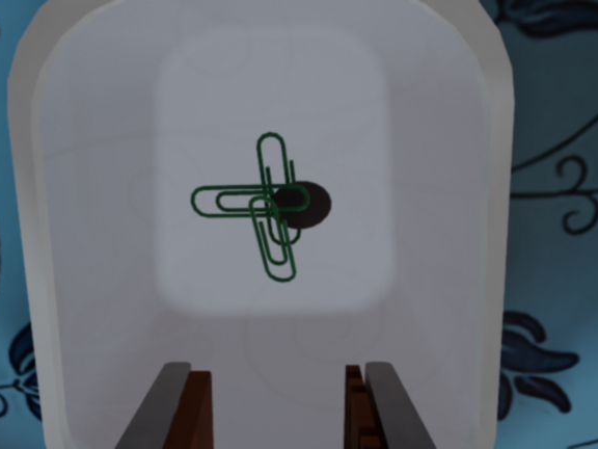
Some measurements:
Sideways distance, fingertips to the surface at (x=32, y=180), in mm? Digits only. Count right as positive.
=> -37
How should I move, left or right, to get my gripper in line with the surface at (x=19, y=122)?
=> left
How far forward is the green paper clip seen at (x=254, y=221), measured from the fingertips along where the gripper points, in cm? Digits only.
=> 5.1
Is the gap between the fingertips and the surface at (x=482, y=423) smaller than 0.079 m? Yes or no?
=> Yes.
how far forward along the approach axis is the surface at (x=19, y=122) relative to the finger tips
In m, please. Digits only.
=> 0.005
